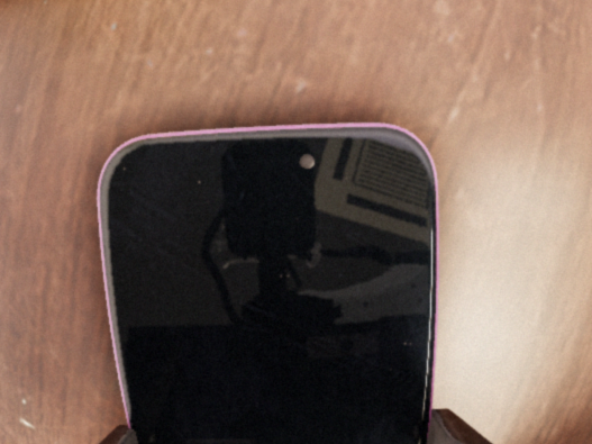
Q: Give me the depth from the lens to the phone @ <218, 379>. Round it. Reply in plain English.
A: It's 8 centimeters away.
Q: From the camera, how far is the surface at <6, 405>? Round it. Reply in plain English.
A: Estimated at 10 centimeters.
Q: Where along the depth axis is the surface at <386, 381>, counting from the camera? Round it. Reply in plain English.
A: It's about 9 centimeters away.
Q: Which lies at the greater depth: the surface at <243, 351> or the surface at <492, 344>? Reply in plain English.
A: The surface at <492, 344> lies farther out.
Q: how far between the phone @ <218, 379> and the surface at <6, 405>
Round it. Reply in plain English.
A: That's roughly 8 centimeters.
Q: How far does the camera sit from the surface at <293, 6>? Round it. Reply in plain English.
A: 9 centimeters or so.
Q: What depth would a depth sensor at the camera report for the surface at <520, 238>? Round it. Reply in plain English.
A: Looks like 10 centimeters.
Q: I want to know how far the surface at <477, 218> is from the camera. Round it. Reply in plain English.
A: About 10 centimeters.
